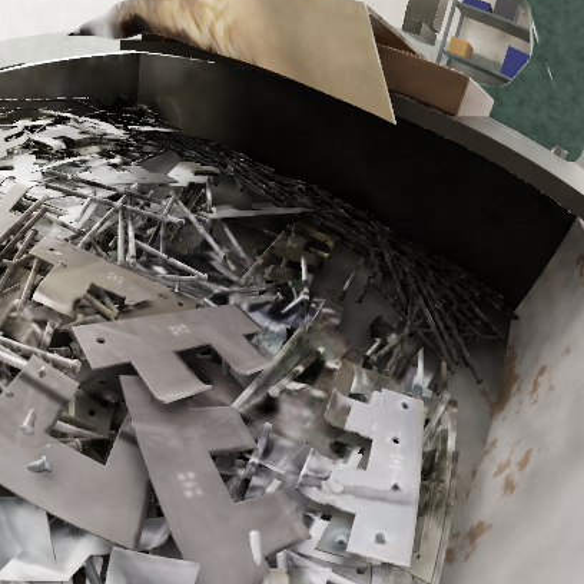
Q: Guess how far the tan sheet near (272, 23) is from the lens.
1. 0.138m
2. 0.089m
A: 1. 0.138m
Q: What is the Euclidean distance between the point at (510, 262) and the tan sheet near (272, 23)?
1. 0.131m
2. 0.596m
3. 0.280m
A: 3. 0.280m
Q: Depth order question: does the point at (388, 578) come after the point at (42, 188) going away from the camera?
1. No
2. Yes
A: 1. No
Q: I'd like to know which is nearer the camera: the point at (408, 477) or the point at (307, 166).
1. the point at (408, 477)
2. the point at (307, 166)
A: 1. the point at (408, 477)
